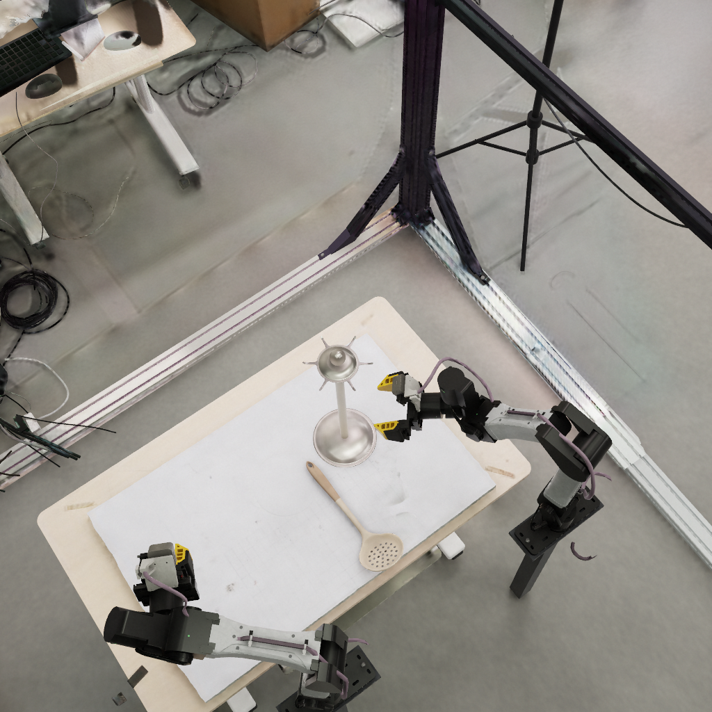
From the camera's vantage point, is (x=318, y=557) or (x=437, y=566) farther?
(x=437, y=566)

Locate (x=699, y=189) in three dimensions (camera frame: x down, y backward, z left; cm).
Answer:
(-58.7, -328.5, -121.2)

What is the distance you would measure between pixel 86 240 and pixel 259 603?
1716mm

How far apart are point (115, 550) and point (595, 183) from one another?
2125 mm

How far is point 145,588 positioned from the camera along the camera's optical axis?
62.53 inches

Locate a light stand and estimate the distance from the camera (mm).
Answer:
[532, 119], 2921 mm

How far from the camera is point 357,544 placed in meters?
2.075

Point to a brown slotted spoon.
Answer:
(388, 538)

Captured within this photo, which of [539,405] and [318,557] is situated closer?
[318,557]

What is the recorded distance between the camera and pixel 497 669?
2.562 meters

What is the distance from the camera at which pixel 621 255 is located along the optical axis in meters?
3.167

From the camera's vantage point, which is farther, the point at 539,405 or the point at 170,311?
the point at 170,311

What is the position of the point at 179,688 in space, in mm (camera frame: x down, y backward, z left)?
(701, -1962, 371)

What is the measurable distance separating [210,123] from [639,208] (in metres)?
1.591

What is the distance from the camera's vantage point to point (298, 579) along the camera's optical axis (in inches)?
80.41

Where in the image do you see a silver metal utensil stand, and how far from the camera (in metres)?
(345, 446), 2.167 metres

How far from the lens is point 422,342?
232.8 centimetres

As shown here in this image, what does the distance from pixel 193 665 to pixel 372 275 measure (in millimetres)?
1560

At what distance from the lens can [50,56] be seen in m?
2.774

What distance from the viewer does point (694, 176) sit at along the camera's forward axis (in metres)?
3.310
